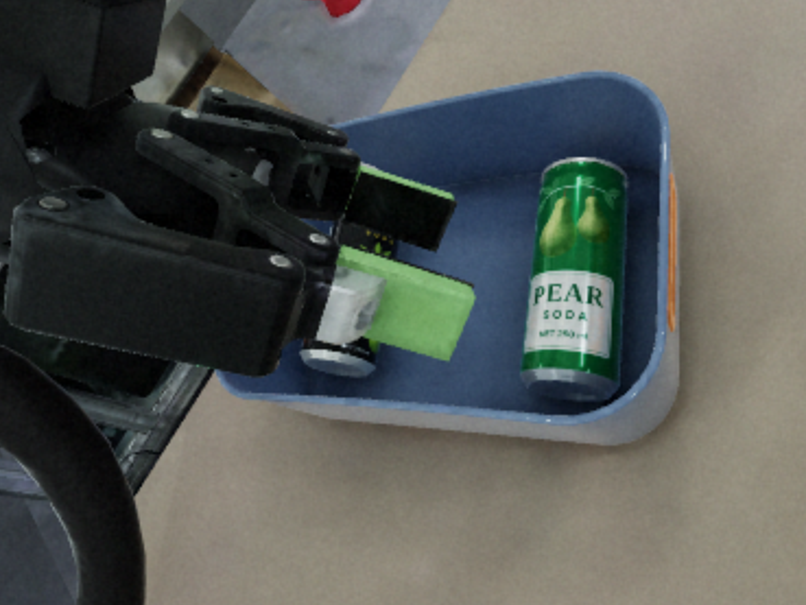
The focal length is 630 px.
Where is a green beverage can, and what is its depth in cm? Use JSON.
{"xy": [571, 350], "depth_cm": 31.9}
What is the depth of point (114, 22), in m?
0.160
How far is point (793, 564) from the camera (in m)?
0.282
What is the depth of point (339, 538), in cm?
40.2
